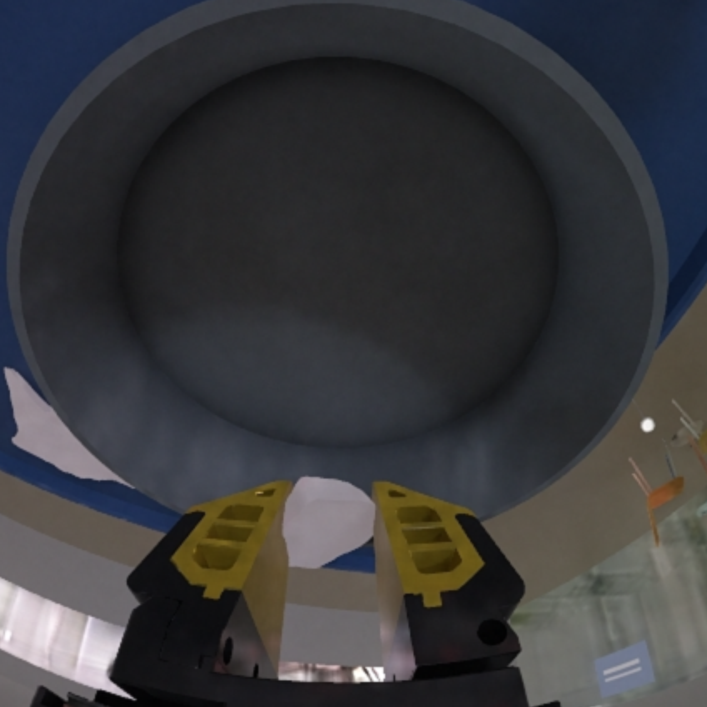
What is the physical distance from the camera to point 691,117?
90 mm

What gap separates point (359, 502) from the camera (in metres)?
0.12

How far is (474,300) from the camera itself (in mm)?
134

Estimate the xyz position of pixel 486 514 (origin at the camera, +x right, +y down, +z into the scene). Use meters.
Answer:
(0.051, 0.062, 0.142)

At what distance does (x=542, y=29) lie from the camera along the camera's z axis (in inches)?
3.18

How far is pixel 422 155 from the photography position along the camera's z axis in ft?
0.34

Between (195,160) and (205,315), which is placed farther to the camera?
(205,315)

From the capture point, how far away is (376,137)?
0.10 m

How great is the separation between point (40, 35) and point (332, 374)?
163mm

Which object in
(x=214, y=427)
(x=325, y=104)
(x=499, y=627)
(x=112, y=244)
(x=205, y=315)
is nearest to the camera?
(x=499, y=627)

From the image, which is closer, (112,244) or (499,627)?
(499,627)

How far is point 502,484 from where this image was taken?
0.469 ft

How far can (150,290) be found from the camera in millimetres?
130

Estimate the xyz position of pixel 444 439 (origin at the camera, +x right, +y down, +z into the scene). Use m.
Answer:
(0.039, 0.037, 0.172)

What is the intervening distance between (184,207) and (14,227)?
0.177 feet

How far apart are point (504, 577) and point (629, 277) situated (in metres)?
0.08

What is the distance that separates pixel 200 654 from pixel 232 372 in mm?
113
